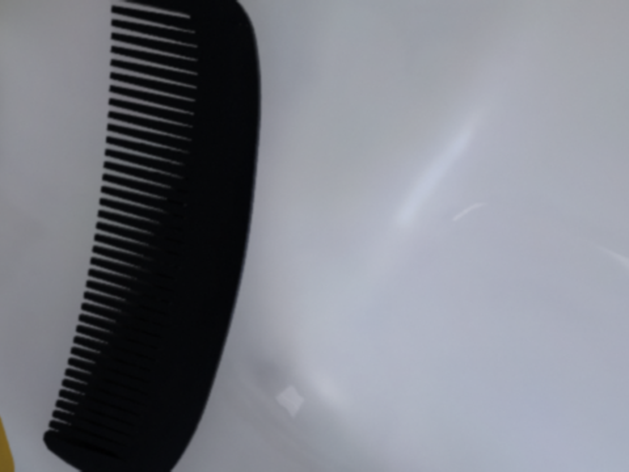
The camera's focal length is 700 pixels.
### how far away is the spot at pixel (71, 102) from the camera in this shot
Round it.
17 centimetres, roughly.

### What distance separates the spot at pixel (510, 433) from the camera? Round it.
It's about 17 centimetres away.

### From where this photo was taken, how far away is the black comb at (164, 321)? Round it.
16 centimetres from the camera.

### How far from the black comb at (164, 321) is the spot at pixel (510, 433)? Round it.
Estimated: 9 centimetres.

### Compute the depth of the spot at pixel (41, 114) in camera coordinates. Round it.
The spot at pixel (41, 114) sits about 17 centimetres away.

